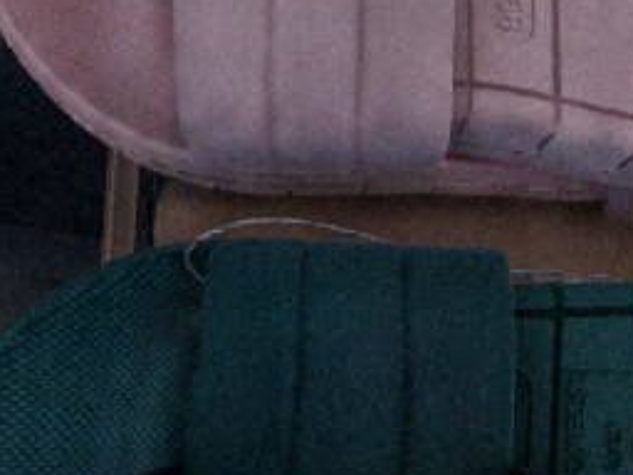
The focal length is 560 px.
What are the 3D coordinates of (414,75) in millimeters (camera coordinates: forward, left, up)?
(145, -25, 39)

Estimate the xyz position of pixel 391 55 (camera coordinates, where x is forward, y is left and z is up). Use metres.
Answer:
(0.145, -0.020, 0.043)

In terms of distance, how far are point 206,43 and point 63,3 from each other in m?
0.056

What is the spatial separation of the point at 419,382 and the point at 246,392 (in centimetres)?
3.9

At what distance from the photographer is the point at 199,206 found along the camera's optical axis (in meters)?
0.188

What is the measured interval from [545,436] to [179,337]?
0.103 meters

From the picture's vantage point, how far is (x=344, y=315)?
12.7cm

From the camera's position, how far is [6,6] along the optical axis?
0.165 m

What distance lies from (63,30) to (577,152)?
15.1 centimetres

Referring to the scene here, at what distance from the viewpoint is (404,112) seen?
14.7 centimetres

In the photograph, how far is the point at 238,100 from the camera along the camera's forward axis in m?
0.151

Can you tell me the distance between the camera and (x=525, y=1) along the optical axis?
0.529ft

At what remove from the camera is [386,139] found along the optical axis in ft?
0.499

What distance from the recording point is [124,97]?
17.7cm

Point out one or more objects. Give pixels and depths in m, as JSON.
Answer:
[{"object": "green slipper", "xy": [342, 359], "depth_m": 0.123}]
